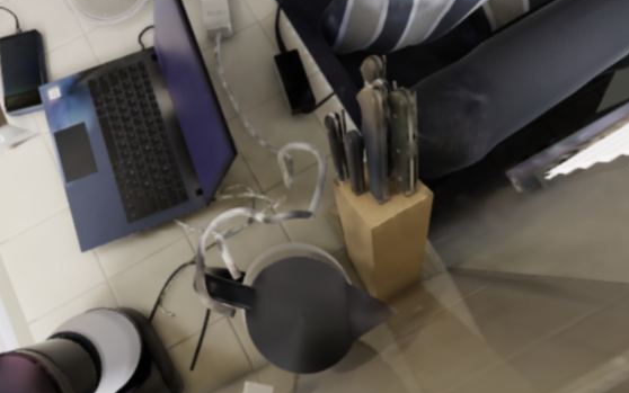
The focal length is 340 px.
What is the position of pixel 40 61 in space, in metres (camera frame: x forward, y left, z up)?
(0.585, 0.525, 0.258)

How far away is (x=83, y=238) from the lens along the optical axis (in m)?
0.53

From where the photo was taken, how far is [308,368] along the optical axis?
35.6cm

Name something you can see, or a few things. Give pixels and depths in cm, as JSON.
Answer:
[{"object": "clear plastic dish", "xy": [95, 9], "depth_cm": 62.4}, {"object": "wooden knife block", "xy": [360, 225], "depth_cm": 43.2}, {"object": "striped pillow", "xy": [351, 25], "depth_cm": 89.9}, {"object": "laptop", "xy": [139, 161], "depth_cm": 56.2}, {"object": "kettle", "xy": [320, 318], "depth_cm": 35.7}]

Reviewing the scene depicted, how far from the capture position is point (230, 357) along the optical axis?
0.55m

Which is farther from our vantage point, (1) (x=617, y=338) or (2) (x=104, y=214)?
(2) (x=104, y=214)

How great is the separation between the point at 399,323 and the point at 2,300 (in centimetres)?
64.8

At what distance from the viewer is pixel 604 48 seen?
887 millimetres

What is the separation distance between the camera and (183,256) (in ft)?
1.88

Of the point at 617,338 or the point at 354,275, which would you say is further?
the point at 354,275

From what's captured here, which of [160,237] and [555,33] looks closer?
[160,237]

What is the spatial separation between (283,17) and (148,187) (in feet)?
1.36

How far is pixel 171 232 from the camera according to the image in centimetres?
57.6

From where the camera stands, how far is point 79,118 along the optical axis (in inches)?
22.24

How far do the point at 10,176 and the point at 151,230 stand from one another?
0.943 ft

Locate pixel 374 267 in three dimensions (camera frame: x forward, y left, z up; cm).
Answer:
(47.1, -7.6, -9.4)

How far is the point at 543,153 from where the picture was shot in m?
0.85

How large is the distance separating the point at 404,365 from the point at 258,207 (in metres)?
0.34
